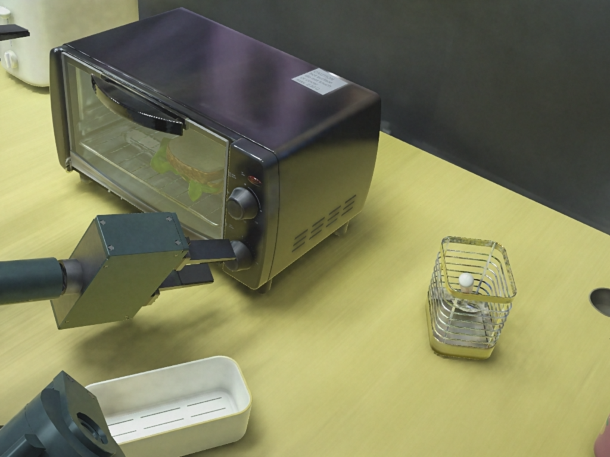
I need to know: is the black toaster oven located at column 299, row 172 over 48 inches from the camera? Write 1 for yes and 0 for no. 0
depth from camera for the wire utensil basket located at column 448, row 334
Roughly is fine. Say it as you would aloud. Thirty-four inches
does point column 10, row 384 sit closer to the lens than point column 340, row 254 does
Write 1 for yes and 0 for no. 1
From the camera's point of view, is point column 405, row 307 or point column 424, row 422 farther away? Point column 405, row 307
